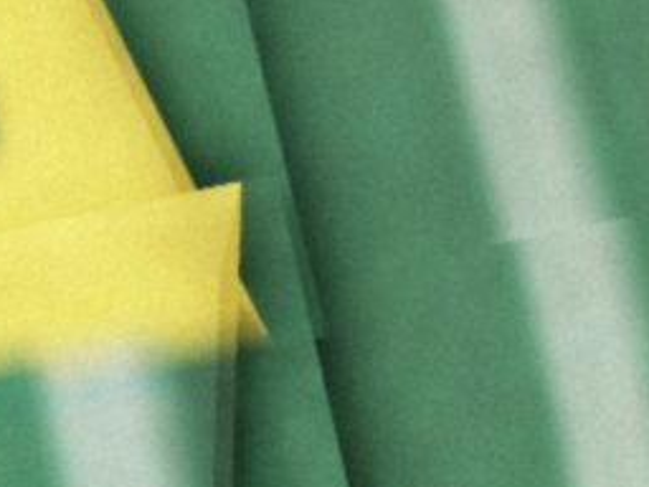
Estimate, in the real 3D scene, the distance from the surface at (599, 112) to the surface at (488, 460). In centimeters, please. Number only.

3

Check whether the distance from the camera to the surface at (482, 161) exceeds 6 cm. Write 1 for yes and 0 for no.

1

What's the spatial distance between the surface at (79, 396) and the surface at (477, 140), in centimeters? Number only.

4

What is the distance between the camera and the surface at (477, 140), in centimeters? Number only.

12

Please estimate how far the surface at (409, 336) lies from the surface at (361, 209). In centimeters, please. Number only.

1

